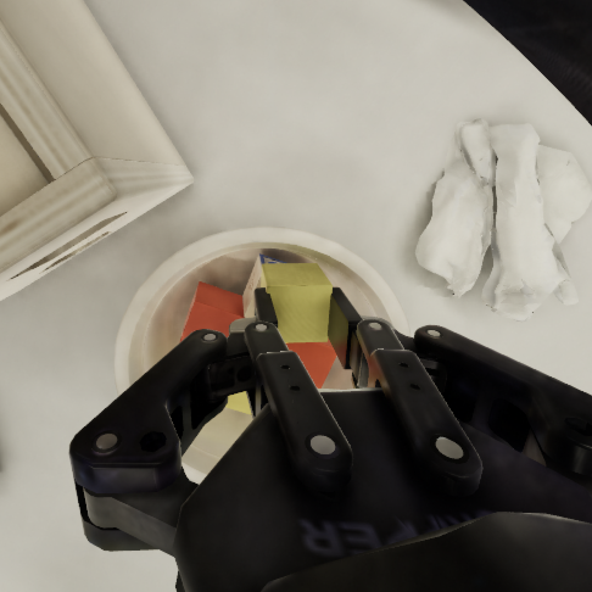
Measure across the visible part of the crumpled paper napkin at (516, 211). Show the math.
Actual size ≈ 10.0 cm
Edge pixels: (487, 305), (539, 142)
Size in the image = √((539 - 487)² + (305 - 142)²) = 171 px
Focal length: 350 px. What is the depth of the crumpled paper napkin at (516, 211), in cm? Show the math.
Distance = focal length × actual size / size in the image = 350 × 10.0 / 171 = 20.5 cm
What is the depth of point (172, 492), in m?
0.076
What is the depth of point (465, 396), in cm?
11.9
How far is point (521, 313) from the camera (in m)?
0.202
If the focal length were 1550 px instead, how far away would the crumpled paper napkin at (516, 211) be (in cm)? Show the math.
Distance = focal length × actual size / size in the image = 1550 × 10.0 / 171 = 90.6 cm
